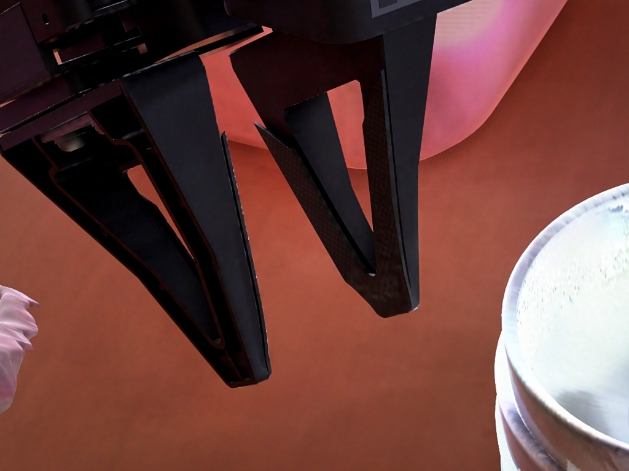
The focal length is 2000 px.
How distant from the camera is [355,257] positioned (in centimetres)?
49.0

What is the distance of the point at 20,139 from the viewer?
0.463 metres

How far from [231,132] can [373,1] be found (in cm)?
42.0

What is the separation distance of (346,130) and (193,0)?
33.5cm

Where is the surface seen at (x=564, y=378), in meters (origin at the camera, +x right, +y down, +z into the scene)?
(0.075, 0.043, 0.598)

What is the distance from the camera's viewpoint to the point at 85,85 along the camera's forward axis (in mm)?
437

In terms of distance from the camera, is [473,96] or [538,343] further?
[473,96]

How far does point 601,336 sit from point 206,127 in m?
0.215

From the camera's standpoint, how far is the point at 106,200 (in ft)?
1.537

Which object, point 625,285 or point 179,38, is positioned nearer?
point 179,38

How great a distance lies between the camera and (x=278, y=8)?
1.283 feet

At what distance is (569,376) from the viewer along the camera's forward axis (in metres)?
0.599

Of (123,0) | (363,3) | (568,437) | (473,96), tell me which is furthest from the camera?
(473,96)

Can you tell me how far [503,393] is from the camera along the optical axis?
0.570m

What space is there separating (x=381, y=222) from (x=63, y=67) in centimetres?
9.1

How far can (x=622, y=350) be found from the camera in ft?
1.992

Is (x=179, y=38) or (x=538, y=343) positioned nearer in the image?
(x=179, y=38)

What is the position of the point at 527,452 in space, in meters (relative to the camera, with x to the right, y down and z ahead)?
(0.059, 0.060, 0.556)

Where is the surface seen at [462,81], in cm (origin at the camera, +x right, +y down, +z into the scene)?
(5.6, -5.8, 75.5)

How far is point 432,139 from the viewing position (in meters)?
0.774

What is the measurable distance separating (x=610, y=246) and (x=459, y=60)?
159mm

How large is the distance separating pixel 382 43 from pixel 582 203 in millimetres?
149

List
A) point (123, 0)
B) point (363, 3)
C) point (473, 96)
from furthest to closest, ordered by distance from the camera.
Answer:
point (473, 96)
point (123, 0)
point (363, 3)
